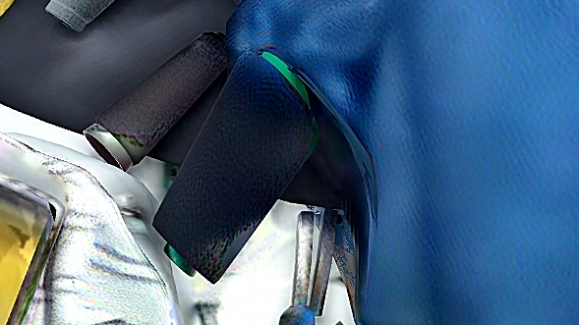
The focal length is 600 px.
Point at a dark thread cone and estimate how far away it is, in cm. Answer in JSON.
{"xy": [163, 98], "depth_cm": 32.6}
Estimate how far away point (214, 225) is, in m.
0.271
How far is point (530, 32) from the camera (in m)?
0.237
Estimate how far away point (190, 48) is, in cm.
34.5
